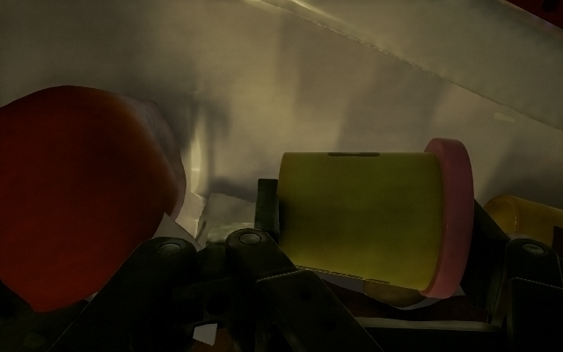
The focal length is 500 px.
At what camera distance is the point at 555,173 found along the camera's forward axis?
0.223 metres

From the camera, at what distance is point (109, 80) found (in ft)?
0.627

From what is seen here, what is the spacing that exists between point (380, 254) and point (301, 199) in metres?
0.029

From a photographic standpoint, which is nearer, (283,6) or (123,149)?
(283,6)

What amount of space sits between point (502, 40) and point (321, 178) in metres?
0.074

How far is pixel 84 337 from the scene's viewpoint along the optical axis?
87 mm

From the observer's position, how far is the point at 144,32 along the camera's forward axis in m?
0.181

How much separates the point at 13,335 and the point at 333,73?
0.170 metres

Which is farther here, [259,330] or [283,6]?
[259,330]

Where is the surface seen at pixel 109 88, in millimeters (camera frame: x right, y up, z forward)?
(-67, 34, 193)

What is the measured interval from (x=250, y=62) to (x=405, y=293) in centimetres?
11.5

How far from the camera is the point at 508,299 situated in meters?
0.103

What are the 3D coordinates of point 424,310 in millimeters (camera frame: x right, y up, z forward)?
(70, -66, 243)

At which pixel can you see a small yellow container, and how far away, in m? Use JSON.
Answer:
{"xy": [379, 225], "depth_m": 0.145}

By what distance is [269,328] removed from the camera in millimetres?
98

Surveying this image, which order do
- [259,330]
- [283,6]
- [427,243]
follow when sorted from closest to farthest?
[283,6], [259,330], [427,243]

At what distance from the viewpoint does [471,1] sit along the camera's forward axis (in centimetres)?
8.3

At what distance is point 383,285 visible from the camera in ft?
0.713
